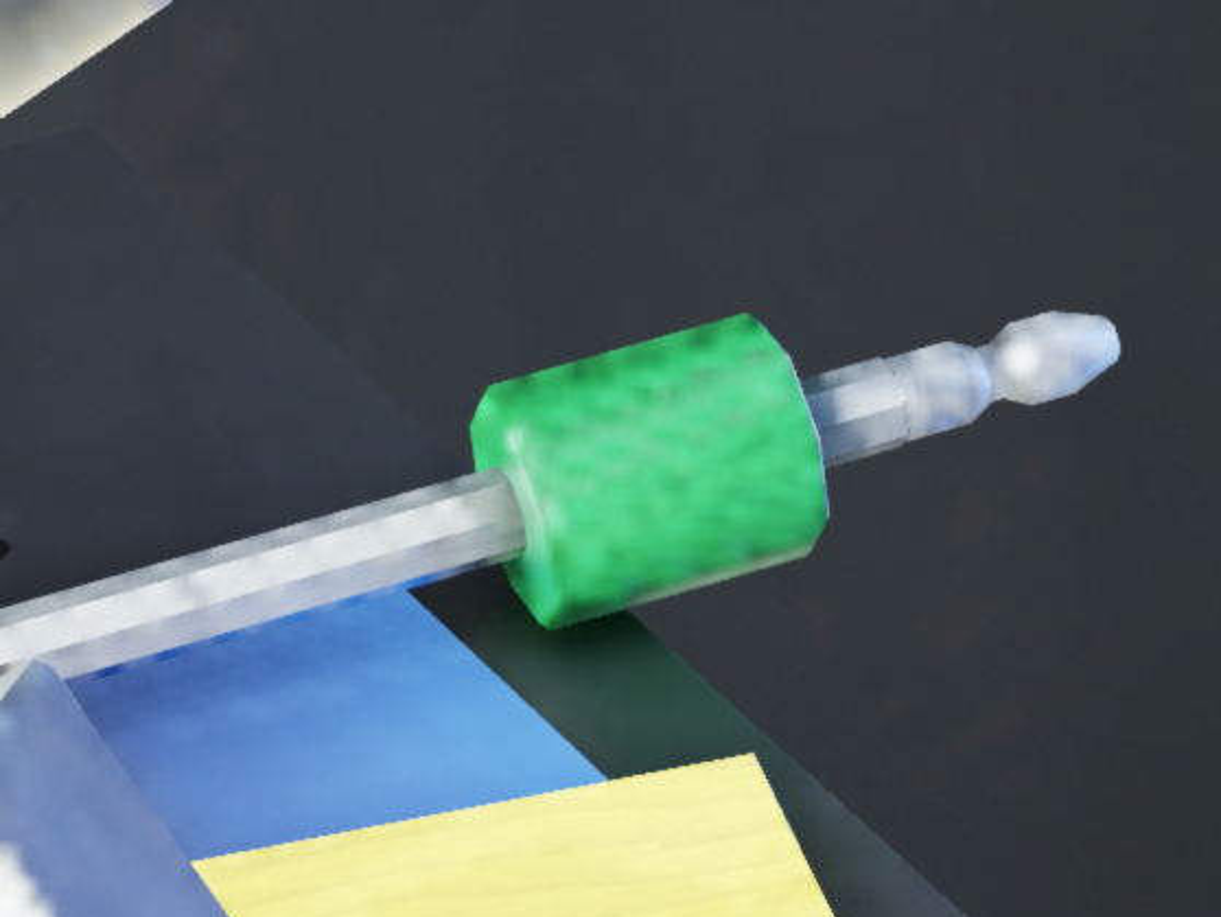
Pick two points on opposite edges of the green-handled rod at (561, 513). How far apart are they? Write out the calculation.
Actual size ≈ 2.0 cm
Opposite edges: (522, 376), (591, 619)
Apparent size = √((591 - 522)² + (619 - 376)²) = 253 px
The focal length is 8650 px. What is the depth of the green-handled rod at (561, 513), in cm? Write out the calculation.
Distance = focal length · actual size / apparent size = 8650 · 2.0 / 253 = 68.4 cm
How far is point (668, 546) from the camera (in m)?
0.69
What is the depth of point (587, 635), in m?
0.70
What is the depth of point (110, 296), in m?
0.76
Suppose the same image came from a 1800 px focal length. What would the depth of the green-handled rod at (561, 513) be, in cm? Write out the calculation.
Distance = focal length · actual size / apparent size = 1800 · 2.0 / 253 = 14.2 cm
